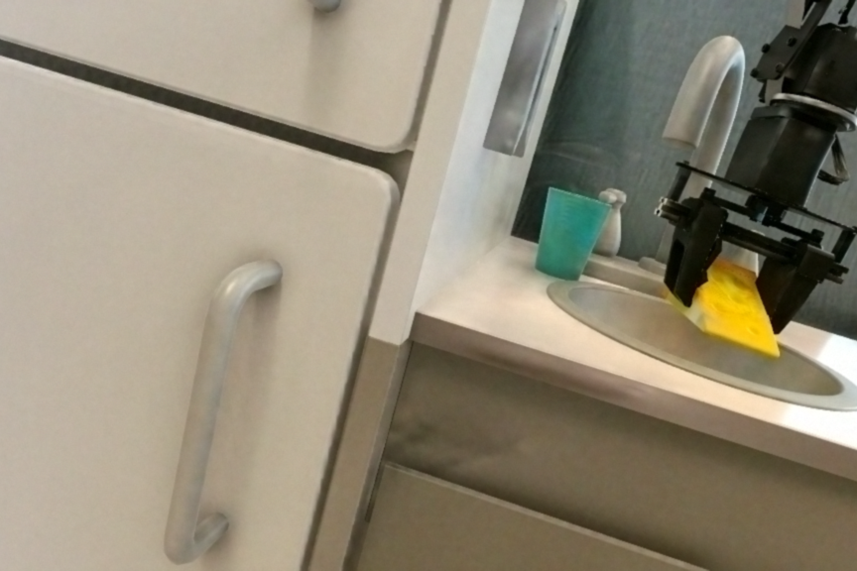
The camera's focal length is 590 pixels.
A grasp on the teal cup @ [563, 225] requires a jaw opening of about 34 millimeters.
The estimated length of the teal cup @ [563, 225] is 52 millimeters.
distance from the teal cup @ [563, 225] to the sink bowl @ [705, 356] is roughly 123 millimeters
